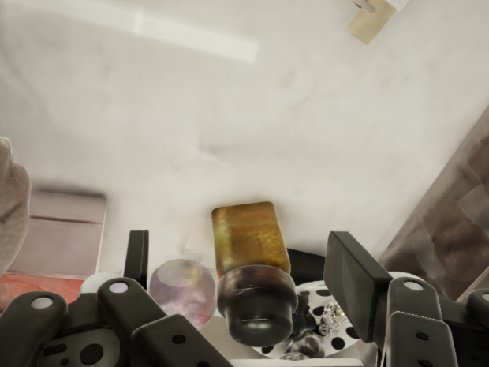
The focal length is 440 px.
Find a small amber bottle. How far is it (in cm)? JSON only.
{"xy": [252, 245], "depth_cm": 26.1}
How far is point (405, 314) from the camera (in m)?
0.100
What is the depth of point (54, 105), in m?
0.238
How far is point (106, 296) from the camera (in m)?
0.110
